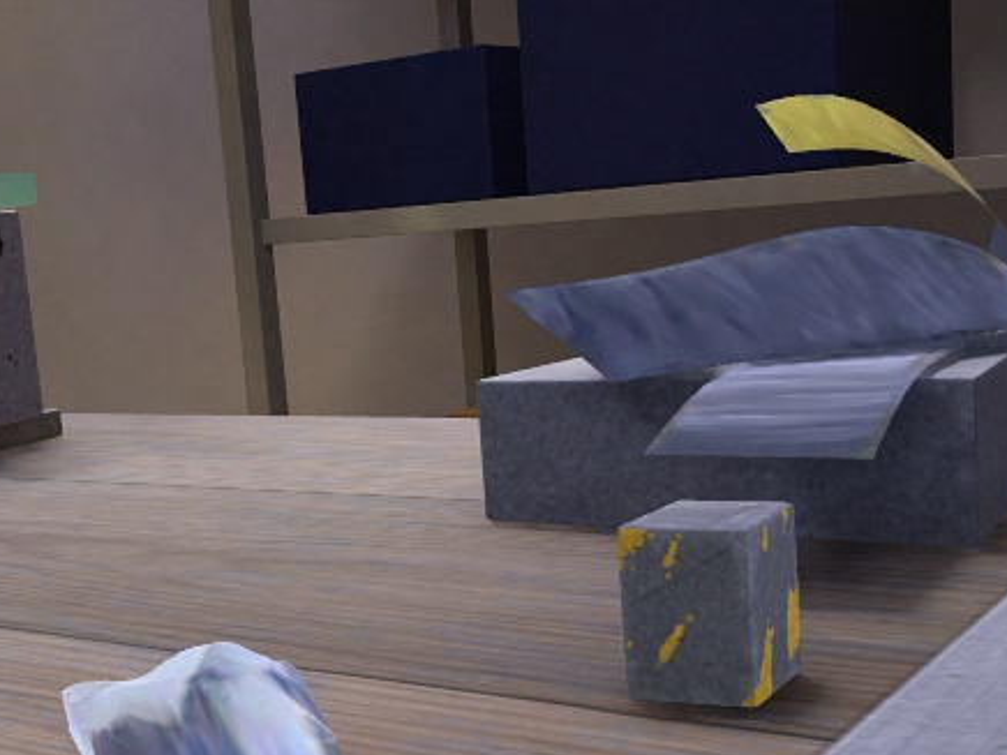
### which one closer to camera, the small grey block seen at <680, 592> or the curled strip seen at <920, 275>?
small grey block

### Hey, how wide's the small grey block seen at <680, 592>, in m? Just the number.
0.022

